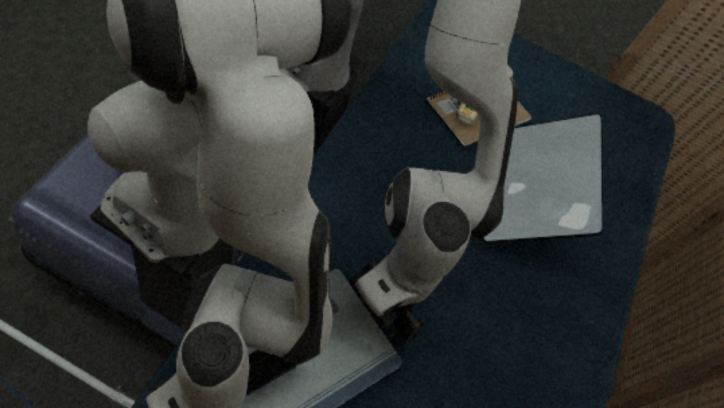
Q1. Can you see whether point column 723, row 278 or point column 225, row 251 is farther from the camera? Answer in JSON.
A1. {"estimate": "point column 723, row 278"}

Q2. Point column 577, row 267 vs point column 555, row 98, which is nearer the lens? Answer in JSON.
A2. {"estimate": "point column 577, row 267"}

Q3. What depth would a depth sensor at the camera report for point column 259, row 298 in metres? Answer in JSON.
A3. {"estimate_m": 0.75}

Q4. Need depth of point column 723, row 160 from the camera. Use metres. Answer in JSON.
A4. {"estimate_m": 1.69}

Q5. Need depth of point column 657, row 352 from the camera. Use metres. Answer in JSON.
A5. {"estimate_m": 1.80}

